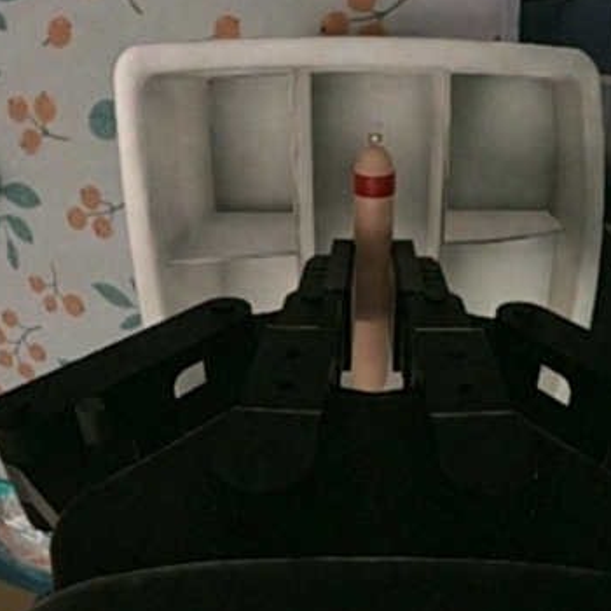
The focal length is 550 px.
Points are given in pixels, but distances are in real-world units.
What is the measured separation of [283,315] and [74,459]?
0.164 ft

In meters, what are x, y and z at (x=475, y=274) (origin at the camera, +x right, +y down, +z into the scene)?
(0.069, -0.011, 0.217)

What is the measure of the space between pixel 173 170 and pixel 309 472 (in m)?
0.133

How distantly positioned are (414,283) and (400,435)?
0.054m

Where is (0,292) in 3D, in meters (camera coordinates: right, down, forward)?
(-0.299, -0.003, 0.490)

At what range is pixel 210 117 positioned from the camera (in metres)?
0.198

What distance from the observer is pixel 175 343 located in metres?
0.102

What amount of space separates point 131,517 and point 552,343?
7.7 centimetres

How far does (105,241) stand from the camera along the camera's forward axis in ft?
1.475

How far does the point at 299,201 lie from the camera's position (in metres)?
0.169

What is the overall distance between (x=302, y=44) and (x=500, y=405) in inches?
4.48

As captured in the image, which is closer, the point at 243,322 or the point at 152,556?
the point at 152,556

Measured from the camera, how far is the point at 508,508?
0.057m

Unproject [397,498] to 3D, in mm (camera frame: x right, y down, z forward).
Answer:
(11, 25, 68)

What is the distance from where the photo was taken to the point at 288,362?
0.087m

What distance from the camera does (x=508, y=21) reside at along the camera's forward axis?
35.2 cm

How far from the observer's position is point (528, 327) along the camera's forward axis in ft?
0.337

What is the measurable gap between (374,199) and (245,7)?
287 mm

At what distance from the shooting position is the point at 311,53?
14.3 cm
